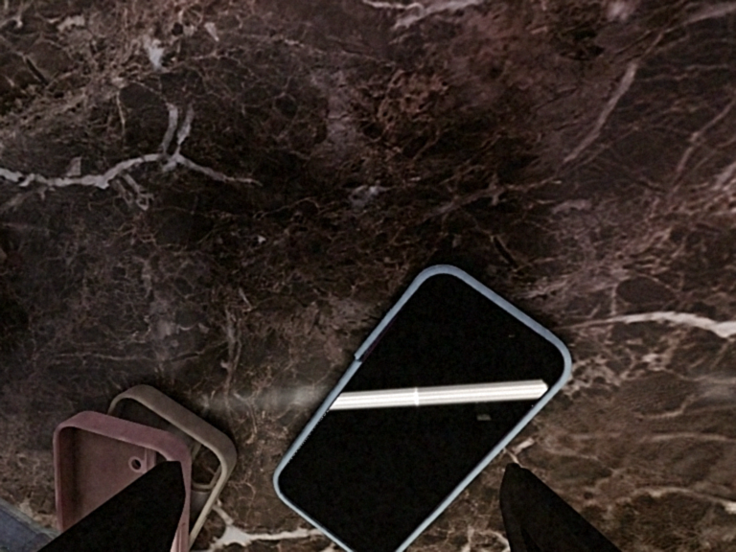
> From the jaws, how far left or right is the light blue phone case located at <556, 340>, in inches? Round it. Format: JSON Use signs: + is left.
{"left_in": -3}
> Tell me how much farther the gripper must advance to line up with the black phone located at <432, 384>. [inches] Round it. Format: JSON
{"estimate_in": 2}
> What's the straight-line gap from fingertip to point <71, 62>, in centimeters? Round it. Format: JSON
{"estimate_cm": 23}
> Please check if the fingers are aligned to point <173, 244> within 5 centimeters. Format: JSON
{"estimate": false}
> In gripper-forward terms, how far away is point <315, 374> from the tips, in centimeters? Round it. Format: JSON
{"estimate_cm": 7}
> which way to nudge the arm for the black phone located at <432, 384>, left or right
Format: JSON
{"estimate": "right"}
